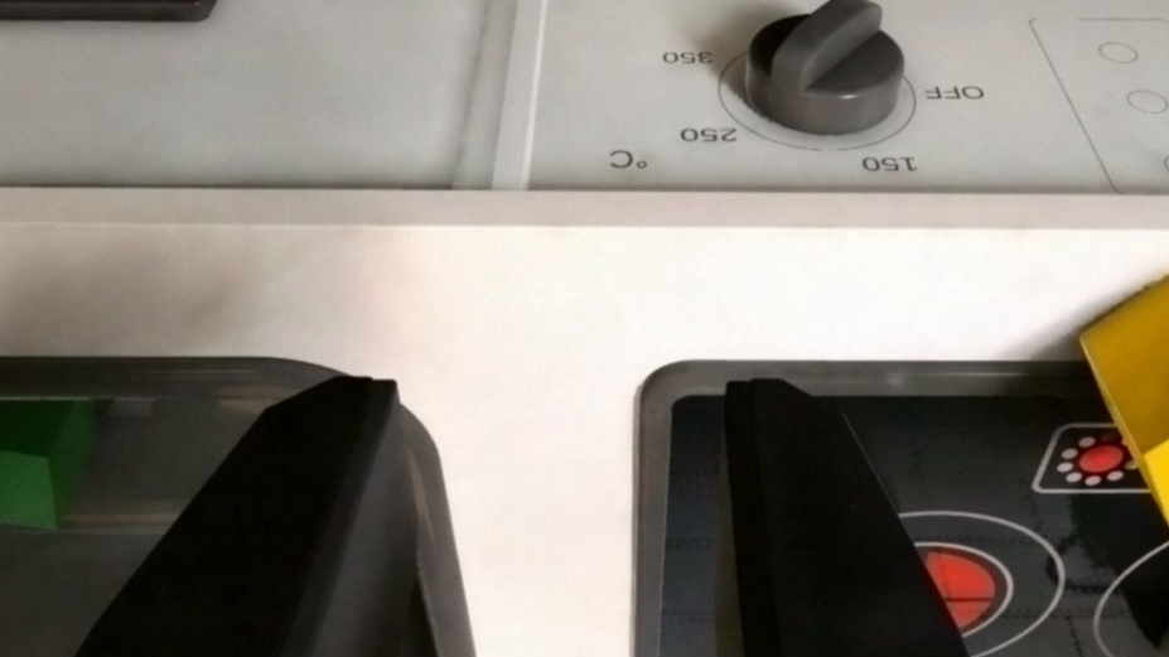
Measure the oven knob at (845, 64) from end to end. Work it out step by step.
Real size ≈ 4.0 cm
Edge pixels: (751, 103), (897, 44)
Size in the image = √((897 − 751)² + (103 − 44)²) = 157 px
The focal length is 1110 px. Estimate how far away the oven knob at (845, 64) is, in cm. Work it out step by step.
Depth = focal length × real size ÷ size in the image = 1110 × 4.0 ÷ 157 = 28.3 cm
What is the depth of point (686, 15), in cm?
31.6
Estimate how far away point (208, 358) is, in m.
0.260
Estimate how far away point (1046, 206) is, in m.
0.242
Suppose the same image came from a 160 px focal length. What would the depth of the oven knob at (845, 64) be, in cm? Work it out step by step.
Depth = focal length × real size ÷ size in the image = 160 × 4.0 ÷ 157 = 4.1 cm
